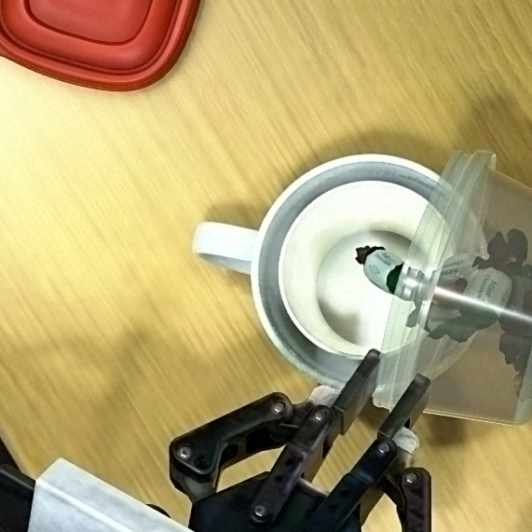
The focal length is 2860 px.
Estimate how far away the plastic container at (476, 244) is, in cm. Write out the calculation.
True span: about 11.1 cm
Edges: (448, 416), (525, 185)
Span in the image = sqrt((525 - 448)^2 + (416 - 185)^2) = 243 px
Distance = focal length * true span / span in the image = 2860 * 11.1 / 243 = 130.6 cm
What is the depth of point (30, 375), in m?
1.519
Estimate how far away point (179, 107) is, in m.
1.525
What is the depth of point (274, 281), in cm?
148.9
